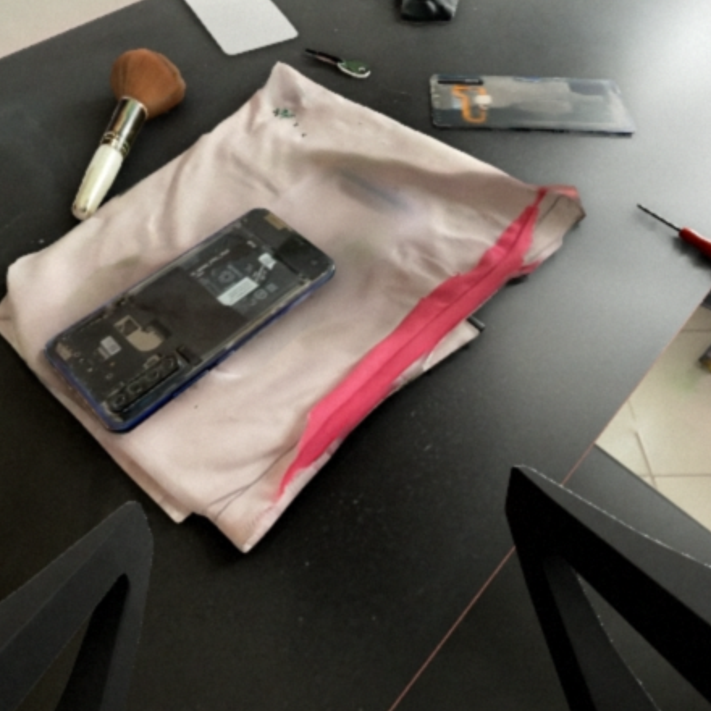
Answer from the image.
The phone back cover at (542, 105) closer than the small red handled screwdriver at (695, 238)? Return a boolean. False
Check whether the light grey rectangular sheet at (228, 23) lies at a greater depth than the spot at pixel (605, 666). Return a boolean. True
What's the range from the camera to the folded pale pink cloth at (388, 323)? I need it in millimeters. Looks like 286 mm.
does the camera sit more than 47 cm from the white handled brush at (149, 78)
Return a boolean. False
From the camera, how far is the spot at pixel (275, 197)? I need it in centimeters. Around 33.6 cm.
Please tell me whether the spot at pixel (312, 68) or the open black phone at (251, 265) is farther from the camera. The spot at pixel (312, 68) is deeper.
